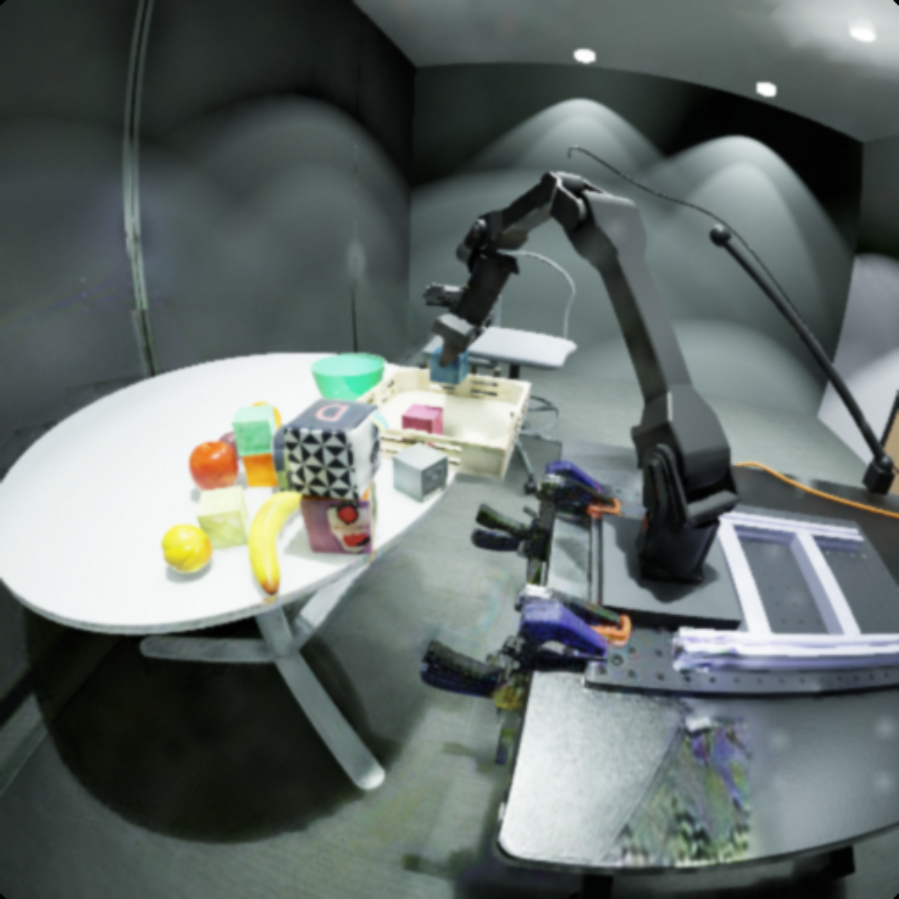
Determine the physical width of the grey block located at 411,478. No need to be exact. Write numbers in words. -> seven centimetres
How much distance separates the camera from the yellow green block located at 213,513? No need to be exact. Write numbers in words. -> forty-five centimetres
